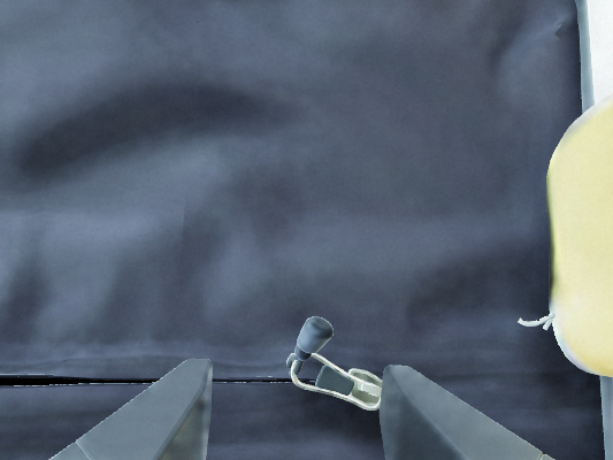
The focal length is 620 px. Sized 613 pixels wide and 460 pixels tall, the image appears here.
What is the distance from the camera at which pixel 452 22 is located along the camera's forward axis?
0.178m

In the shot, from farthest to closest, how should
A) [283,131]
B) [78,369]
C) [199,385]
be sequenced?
[283,131] > [78,369] > [199,385]

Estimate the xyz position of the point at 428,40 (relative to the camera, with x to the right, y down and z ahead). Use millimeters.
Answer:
(34, -53, 174)

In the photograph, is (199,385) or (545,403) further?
(545,403)

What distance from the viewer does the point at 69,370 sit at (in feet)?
0.461

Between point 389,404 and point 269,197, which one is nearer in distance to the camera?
point 389,404

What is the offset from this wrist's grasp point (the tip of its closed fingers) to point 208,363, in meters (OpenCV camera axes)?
(-0.014, -0.006, -0.007)

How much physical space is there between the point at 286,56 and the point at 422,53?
3.9cm

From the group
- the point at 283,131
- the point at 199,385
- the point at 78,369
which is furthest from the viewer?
the point at 283,131

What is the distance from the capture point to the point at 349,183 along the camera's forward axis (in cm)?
16.4

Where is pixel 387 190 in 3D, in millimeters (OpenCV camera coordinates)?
(21, -11, 166)

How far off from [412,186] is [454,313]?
0.115 ft

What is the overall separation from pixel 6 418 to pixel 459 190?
0.405ft

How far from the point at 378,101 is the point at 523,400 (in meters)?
0.085

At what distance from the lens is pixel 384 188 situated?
6.51 inches

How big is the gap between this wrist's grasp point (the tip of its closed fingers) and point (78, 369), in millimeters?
60

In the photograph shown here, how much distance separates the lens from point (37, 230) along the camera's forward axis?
15.1 cm

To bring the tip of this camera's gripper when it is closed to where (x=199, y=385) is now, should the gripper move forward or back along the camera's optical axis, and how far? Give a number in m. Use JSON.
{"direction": "back", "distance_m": 0.017}

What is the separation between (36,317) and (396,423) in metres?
0.092

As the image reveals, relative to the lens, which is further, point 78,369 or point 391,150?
point 391,150

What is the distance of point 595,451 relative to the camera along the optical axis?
0.493 feet

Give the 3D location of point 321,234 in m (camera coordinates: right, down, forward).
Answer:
(0.004, 0.001, 0.160)

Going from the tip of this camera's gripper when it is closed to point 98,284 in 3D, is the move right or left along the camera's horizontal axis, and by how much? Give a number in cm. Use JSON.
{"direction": "left", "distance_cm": 4.7}

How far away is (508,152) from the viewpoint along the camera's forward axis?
17.7 centimetres

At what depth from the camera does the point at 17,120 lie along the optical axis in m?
0.151

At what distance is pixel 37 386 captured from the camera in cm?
13.6
